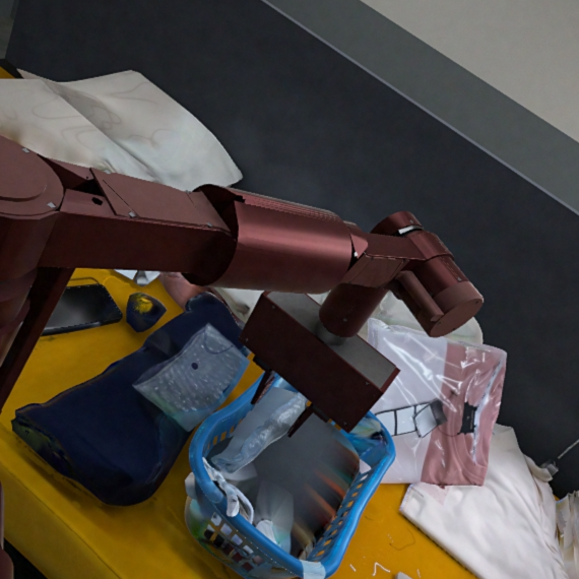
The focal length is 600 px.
How far from the camera would you say the blue plastic basket @ <272, 572> is?
(a) 282 cm
(b) 134 cm
(c) 64 cm
(d) 592 cm
Answer: c
What's the z-distance of the navy garment @ <77, 431> from the camera?
(a) 64 cm
(b) 31 cm
(c) 7 cm
(d) 15 cm
Answer: a
depth from camera for pixel <574, 508>
(a) 103 cm
(b) 66 cm
Answer: a
How far away does pixel <283, 218> sit from the point where this was shot?
(a) 20 cm
(b) 64 cm
(c) 114 cm
(d) 36 cm
Answer: d
I'd like the distance from the camera to pixel <56, 417>.
(a) 19 cm
(b) 10 cm
(c) 35 cm
(d) 64 cm
Answer: d
Tell me the distance from the viewpoint to pixel <469, 401>.
(a) 43 cm
(b) 145 cm
(c) 64 cm
(d) 96 cm
Answer: d
I'd like the distance from the camera to pixel <210, 308>.
(a) 210 cm
(b) 90 cm
(c) 137 cm
Answer: b
Of pixel <84, 143> and pixel <256, 472>, which is a longer way from the camera?
(a) pixel <84, 143>
(b) pixel <256, 472>
Answer: a
